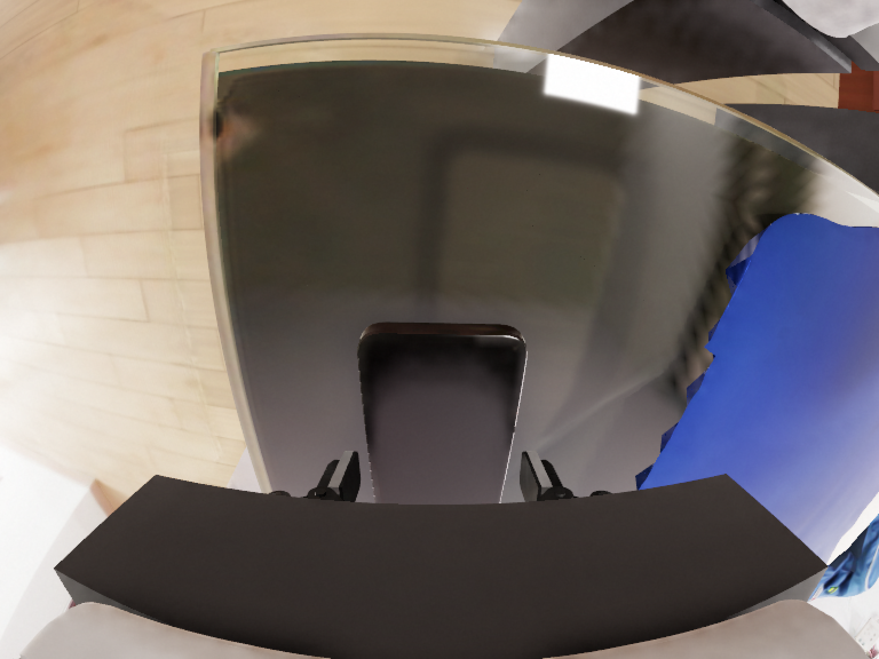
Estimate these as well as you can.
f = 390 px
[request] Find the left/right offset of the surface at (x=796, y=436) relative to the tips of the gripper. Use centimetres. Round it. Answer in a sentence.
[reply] It's 29 cm to the right.
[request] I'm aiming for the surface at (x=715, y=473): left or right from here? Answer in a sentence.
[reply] It's right for the surface at (x=715, y=473).
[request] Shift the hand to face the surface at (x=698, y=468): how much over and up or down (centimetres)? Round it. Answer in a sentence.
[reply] 18 cm to the right and 3 cm down should do it.
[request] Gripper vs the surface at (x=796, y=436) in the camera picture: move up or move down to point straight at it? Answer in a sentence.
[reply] Camera frame says down.
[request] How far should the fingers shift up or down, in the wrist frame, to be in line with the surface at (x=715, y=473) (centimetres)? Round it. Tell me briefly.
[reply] Roughly 4 cm down.
